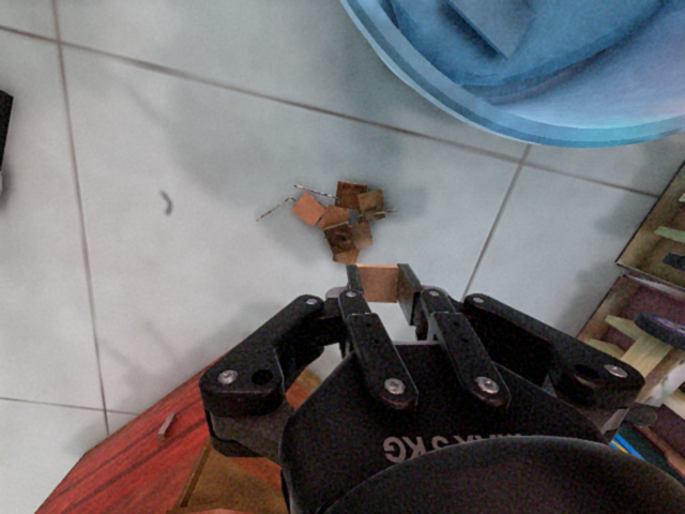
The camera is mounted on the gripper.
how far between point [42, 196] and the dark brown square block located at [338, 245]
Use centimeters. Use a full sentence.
From point [42, 196] to the dark brown square block located at [338, 245] it is 28.2 cm.
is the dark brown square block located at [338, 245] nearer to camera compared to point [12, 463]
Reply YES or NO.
YES
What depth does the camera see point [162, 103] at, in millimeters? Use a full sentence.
The depth of point [162, 103] is 228 mm.
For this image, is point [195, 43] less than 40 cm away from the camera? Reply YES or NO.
YES
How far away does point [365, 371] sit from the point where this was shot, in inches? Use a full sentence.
The depth of point [365, 371] is 3.1 in.
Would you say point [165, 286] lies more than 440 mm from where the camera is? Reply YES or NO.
NO
